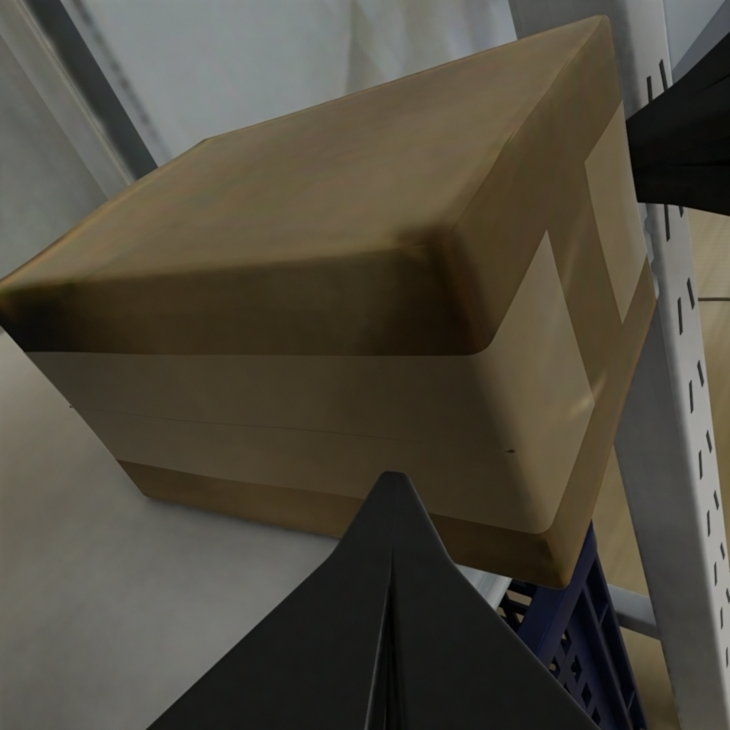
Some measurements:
Operator: Is the point at (x=680, y=413) or the brown box @ (x=366, y=273) the nearer one? Reply in plain English.
Robot: In this photo, of the point at (x=680, y=413) and the brown box @ (x=366, y=273), the one closer to the camera is the brown box @ (x=366, y=273).
Operator: For my depth test, please say which of the point at (x=289, y=592) and the point at (x=410, y=183) is the farther object. Reply in plain English.
Robot: In terms of distance to the camera, between the point at (x=289, y=592) and the point at (x=410, y=183) the larger belongs to the point at (x=289, y=592).
Operator: For this image, determine the depth of the point at (x=389, y=480). Answer in metres. Reply in plain English.
Robot: The z-distance from the camera to the point at (x=389, y=480) is 0.11 m.
Operator: Which is more close to camera, the point at (x=232, y=294) or the point at (x=695, y=625)? Reply in plain English.
Robot: In the comparison between the point at (x=232, y=294) and the point at (x=695, y=625), the closer to the camera is the point at (x=232, y=294).
Operator: Checking: how far is the brown box @ (x=366, y=273) from the point at (x=695, y=625)? Answer in metres. Reply in plain English.
Robot: The brown box @ (x=366, y=273) and the point at (x=695, y=625) are 0.44 m apart.
Operator: 0.2 m: is the point at (x=431, y=157) farther than that from the camera?
Robot: nope
Operator: What's the distance between the point at (x=680, y=413) and the point at (x=410, y=183)? Answer in metres. Reply in plain English.
Robot: Between the point at (x=680, y=413) and the point at (x=410, y=183), the distance is 0.26 m.
